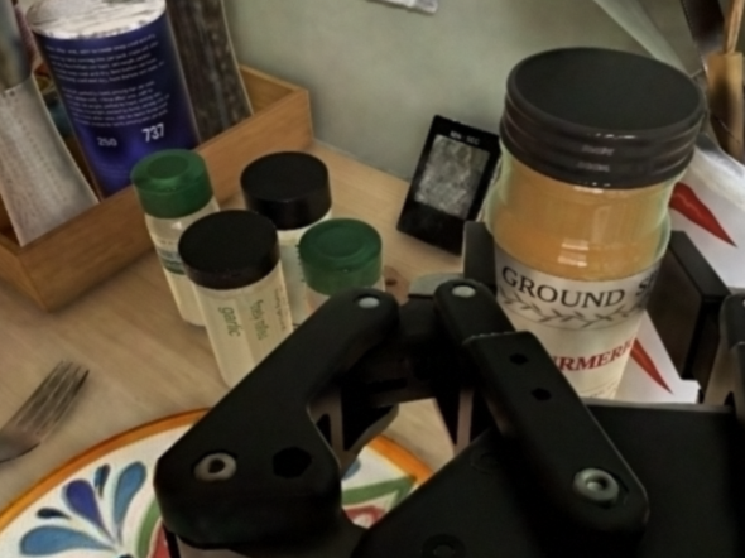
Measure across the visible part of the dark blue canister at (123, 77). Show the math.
Real span ≈ 8.3 cm
Endpoints: (61, 103), (177, 55)
Span in pixels = √((177 - 61)² + (103 - 55)²) = 126 px
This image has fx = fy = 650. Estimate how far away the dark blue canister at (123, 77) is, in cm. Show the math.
Depth = focal length · real span / span in pixels = 650 · 8.3 / 126 = 42.8 cm
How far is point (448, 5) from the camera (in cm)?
43.5
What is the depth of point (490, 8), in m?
0.42
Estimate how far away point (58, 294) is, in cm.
43.2
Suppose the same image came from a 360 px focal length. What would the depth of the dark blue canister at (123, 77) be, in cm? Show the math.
Depth = focal length · real span / span in pixels = 360 · 8.3 / 126 = 23.7 cm
